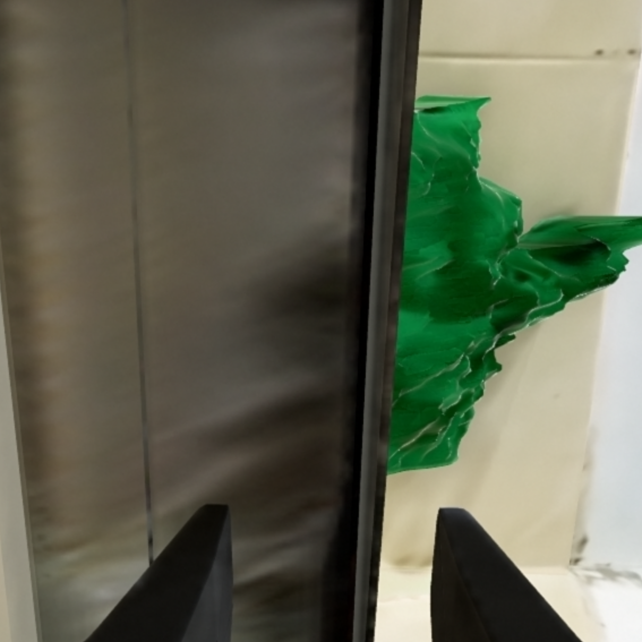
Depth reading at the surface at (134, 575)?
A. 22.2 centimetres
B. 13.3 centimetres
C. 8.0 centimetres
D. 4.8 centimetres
B

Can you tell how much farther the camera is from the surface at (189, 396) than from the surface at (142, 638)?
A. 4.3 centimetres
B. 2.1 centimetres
A

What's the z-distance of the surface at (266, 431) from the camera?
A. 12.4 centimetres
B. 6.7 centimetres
A

